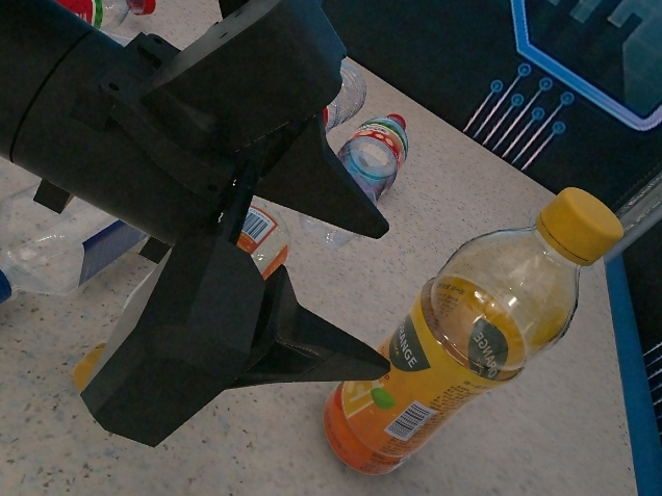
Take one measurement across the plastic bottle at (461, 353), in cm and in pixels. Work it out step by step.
True span ≈ 5.4 cm
Endpoints: (412, 304), (495, 387)
Apparent span = √((495 - 412)² + (387 - 304)²) = 117 px
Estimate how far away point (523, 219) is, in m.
0.65
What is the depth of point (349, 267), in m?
0.42
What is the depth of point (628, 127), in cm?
69.1
